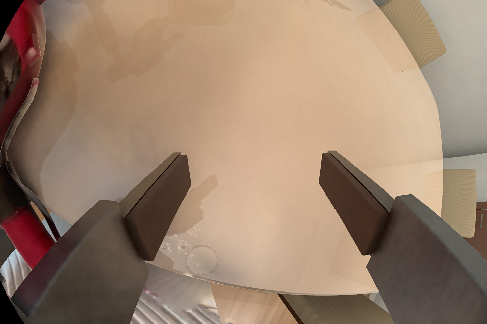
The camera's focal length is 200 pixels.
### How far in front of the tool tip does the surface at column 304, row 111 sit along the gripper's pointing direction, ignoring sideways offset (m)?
0.138 metres from the fingertips.

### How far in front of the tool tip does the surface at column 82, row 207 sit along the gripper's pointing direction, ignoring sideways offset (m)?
0.009 metres from the fingertips.

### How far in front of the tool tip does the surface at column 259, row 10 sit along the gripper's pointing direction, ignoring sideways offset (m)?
0.182 metres from the fingertips.

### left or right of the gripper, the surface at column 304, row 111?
Should be right.

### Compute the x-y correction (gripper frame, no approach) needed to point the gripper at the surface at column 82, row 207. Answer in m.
Move 0.130 metres left and 0.034 metres down.

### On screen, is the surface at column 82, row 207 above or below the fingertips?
The surface at column 82, row 207 appears below the fingertips in the camera image.

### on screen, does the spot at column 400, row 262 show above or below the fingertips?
The spot at column 400, row 262 appears below the fingertips in the camera image.

